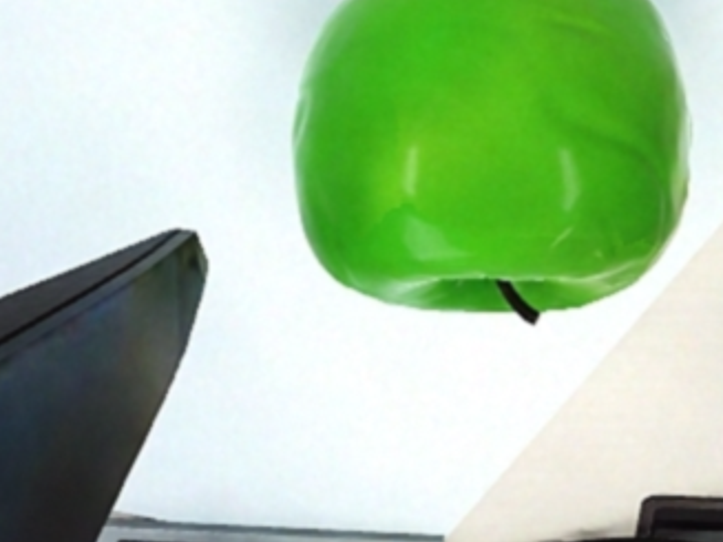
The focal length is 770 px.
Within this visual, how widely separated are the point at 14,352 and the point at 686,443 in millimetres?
278

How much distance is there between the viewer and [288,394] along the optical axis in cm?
30.6

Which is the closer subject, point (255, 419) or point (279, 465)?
point (255, 419)

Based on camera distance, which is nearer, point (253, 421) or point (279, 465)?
point (253, 421)

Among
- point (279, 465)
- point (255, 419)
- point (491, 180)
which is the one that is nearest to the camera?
point (491, 180)

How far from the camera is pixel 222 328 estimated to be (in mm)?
281

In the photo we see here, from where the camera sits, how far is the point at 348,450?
0.33 m

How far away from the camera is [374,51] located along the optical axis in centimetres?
12.1

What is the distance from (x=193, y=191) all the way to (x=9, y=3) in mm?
68

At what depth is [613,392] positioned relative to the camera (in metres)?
0.28

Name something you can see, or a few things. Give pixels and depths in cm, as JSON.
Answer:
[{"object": "green apple", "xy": [564, 109], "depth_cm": 11.3}]

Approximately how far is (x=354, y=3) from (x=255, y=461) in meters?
0.25

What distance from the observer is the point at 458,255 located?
0.402 ft

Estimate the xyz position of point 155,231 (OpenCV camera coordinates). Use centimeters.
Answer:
(-6.2, -1.3, 25.0)

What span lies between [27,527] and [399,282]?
64mm

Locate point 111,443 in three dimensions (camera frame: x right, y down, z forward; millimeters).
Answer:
(-31, 21, 107)

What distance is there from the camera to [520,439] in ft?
1.02

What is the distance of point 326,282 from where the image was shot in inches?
10.15
